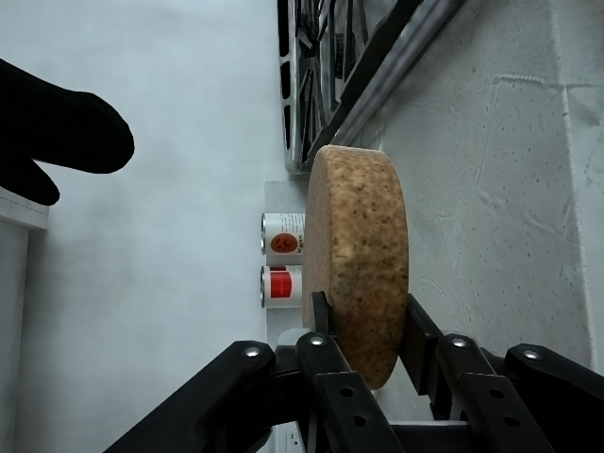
The z-distance from the camera to the surface at (139, 293) is 77.1 centimetres.
The distance from the camera to the black oven mitt seen at (78, 131) is 49.4 centimetres.
The actual distance between the black oven mitt seen at (78, 131) and the surface at (594, 362) is close to 53.2 centimetres.
Of the pair the surface at (203, 120) and the surface at (324, 393), the one farther out is the surface at (203, 120).
Between the surface at (324, 393) and the surface at (553, 276), the distance is 16.7 centimetres.
